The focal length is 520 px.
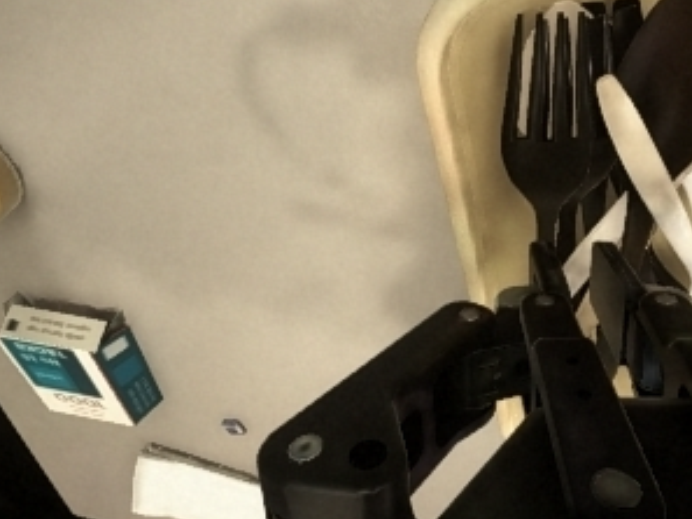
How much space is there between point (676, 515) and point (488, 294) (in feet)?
0.381

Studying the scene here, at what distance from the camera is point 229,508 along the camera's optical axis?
1.740 ft

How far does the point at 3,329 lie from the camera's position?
0.367 m

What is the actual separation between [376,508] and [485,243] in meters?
0.107

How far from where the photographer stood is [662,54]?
13.0 centimetres

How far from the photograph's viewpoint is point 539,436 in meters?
0.085

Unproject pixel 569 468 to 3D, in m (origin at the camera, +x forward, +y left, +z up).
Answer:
(0.071, -0.032, -0.028)

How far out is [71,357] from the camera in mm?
367

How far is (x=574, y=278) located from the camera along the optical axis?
0.198 meters

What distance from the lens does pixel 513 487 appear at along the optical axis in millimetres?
77

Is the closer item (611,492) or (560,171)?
(611,492)

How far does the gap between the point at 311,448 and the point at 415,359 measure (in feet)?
0.089

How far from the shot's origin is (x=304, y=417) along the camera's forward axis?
3.74 inches

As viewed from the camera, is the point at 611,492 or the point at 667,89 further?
the point at 667,89

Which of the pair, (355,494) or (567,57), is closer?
(355,494)

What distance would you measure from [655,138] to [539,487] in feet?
0.410

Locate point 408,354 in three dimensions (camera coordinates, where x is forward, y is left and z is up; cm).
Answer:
(10.7, -1.5, -1.8)
